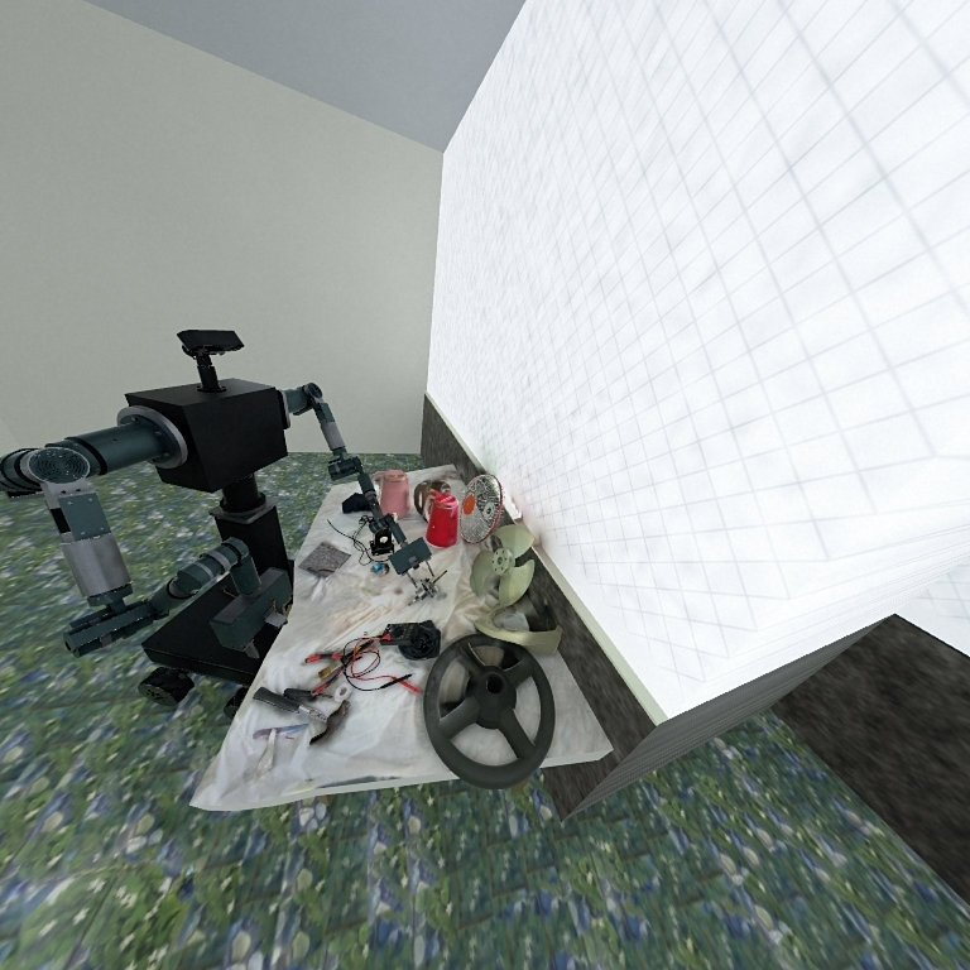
<question>Depth comparison between the pale green fan blade near (512,591) and the red kettle near (442,526): which is farther?</question>
<answer>Looks like the red kettle.</answer>
<question>Estimate the distance between the camera and the black spoked wheel.</question>
<answer>884 millimeters.</answer>
<question>What is the width of the black spoked wheel?</question>
<answer>I'd put it at 389 millimeters.</answer>
<question>what's the real distance the pale green fan blade near (512,591) to the red kettle near (442,526)</question>
<answer>Roughly 454 millimeters in a straight line.</answer>
